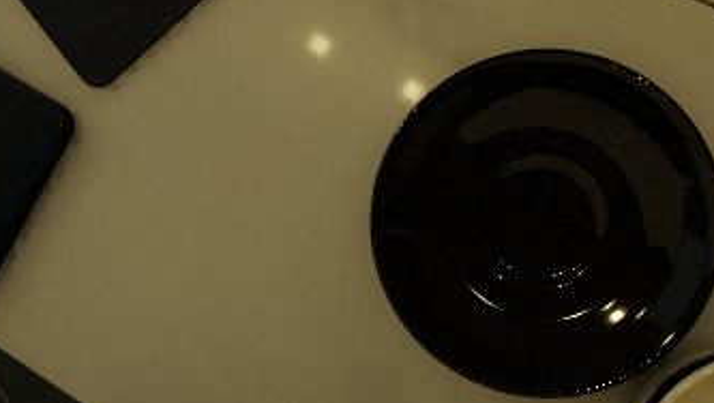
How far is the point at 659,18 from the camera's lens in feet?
0.924

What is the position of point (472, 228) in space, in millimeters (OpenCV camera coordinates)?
(57, 13, 277)

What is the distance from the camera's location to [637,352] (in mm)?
248

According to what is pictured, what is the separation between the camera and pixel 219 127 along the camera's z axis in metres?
0.333

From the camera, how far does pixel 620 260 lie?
261 millimetres

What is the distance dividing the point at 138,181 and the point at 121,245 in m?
0.037

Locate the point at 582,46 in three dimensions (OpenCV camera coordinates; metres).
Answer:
(0.116, -0.080, 0.290)

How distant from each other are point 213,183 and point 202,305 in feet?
0.220

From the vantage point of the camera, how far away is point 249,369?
32.3 centimetres

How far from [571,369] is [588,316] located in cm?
2.6

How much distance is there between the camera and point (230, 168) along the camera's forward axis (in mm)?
331

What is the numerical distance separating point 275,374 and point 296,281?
0.051 meters

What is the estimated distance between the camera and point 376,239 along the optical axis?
0.898ft

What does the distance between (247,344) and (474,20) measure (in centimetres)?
21.1

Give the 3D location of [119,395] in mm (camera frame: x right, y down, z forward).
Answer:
(-129, 107, 340)

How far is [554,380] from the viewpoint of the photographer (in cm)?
25.6

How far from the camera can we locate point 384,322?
12.09 inches

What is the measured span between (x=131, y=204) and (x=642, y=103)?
0.273m
